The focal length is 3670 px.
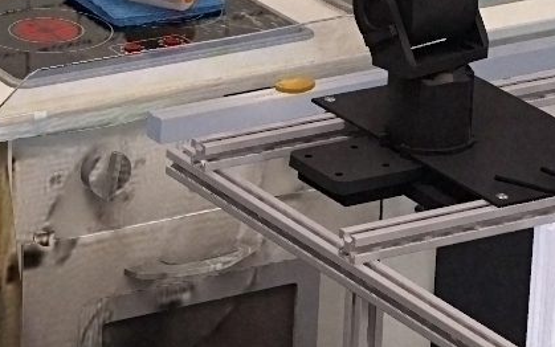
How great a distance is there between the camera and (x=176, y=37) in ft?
9.658

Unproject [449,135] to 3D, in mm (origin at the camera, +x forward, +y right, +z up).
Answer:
(2632, 123, 27)

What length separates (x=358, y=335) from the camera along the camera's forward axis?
2505mm

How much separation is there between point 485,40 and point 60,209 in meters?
0.392

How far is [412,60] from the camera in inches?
102.44

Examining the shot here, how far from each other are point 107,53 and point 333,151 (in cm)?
32.1

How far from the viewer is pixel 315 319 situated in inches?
118.56

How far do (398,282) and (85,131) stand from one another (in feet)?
1.416

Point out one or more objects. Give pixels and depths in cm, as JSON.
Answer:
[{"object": "gray stove knob", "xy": [102, 182], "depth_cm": 283.3}, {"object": "blue folded towel", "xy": [107, 0], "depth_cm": 299.4}]

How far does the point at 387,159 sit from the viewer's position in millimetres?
2633

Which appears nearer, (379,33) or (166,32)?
(379,33)

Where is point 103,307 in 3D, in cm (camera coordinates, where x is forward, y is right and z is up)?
(288.9, -13.7, -10.6)

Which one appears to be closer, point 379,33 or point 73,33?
point 379,33

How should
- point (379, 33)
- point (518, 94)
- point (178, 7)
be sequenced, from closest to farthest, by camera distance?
1. point (379, 33)
2. point (518, 94)
3. point (178, 7)

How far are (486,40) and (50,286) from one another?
0.428 metres

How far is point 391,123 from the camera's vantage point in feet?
8.678

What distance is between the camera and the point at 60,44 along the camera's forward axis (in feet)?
9.572

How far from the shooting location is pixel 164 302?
292.0 centimetres
